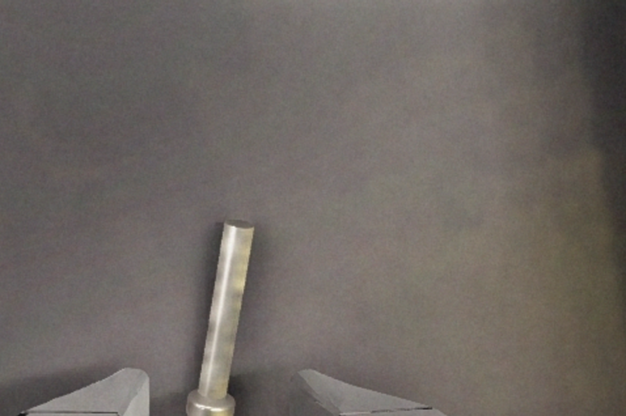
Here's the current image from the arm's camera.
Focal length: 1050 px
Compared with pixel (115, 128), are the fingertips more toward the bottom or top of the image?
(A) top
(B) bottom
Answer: B
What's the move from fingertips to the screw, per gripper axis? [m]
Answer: left by 0.000 metres, down by 0.007 metres and forward by 0.008 metres
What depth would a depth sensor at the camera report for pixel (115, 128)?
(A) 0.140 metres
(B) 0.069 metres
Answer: A
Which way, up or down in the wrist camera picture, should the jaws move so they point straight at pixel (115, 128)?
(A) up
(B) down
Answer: A
